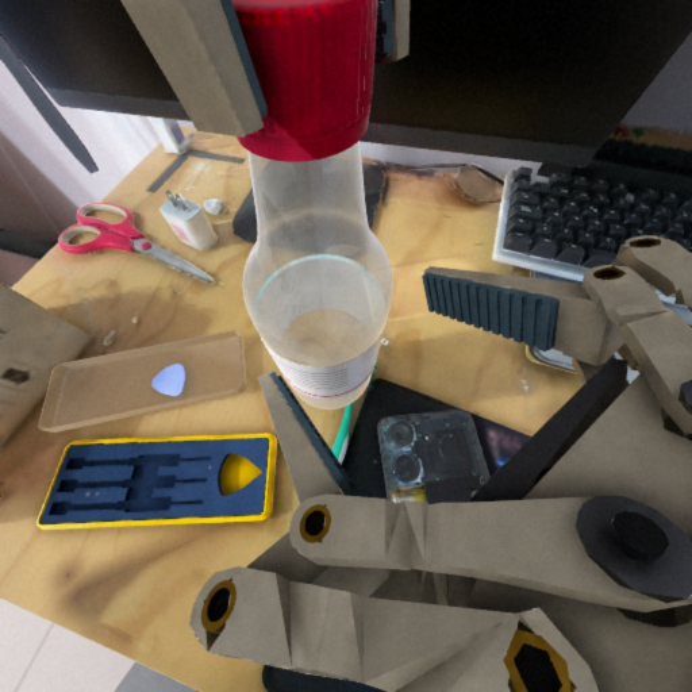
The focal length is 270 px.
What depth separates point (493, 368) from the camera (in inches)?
10.15

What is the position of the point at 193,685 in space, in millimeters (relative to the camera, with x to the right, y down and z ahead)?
(-94, 210, 168)

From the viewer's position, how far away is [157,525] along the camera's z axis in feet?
0.670

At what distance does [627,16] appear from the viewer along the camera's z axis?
0.154 m

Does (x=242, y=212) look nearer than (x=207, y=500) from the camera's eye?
No

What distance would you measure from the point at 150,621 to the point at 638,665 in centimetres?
26.7

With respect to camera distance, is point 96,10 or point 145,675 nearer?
point 96,10

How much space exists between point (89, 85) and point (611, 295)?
0.436m

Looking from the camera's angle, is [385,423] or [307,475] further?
[385,423]

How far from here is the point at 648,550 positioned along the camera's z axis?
0.097ft

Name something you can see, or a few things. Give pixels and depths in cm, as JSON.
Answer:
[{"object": "red-handled scissors", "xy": [154, 252], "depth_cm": 31.3}, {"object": "clear bottle", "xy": [303, 291], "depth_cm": 8.9}, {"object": "dark blue tray", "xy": [146, 480], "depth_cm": 21.0}, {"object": "clear case lid", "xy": [87, 381], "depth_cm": 25.1}, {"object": "white plug charger", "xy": [195, 225], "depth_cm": 29.5}, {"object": "yellow screwdriver case", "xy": [196, 519], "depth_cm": 19.4}]

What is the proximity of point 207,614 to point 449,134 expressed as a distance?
0.999ft

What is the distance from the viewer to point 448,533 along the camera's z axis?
0.040m

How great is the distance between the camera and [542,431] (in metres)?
0.051

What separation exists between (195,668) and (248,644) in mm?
224

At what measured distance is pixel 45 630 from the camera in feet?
2.405

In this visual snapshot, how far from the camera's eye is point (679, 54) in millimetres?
238

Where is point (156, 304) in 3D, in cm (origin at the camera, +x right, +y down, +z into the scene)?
(-20.4, -4.4, 29.0)
